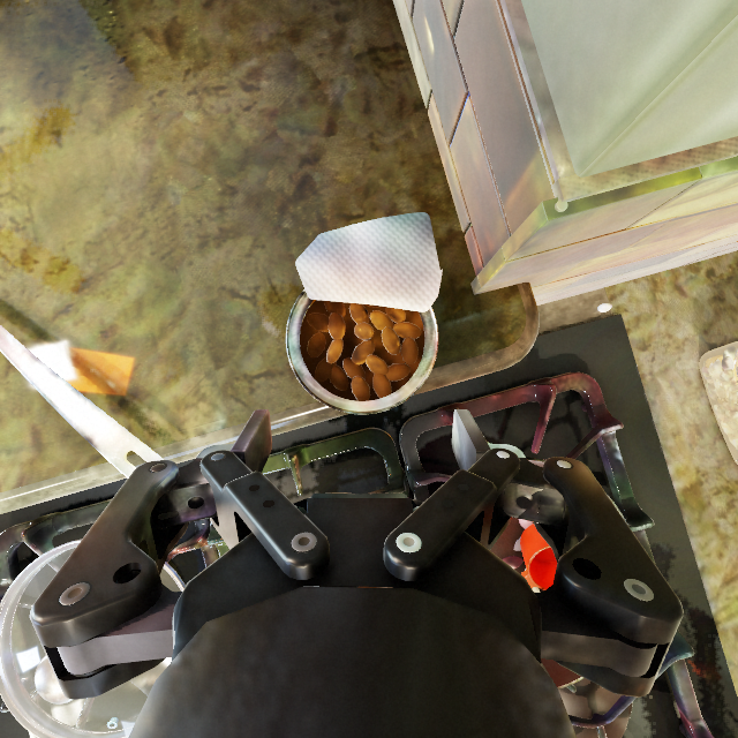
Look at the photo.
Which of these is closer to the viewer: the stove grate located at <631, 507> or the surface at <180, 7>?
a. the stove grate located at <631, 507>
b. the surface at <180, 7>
b
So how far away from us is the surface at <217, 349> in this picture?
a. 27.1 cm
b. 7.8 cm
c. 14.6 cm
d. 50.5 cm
a
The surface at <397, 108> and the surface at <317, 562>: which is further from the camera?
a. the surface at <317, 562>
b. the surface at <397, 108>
b
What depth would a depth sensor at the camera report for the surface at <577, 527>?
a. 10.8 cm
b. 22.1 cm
a
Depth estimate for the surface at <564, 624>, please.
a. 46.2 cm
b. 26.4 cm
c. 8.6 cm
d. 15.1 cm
c
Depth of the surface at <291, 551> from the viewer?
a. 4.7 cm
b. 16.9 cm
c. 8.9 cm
c
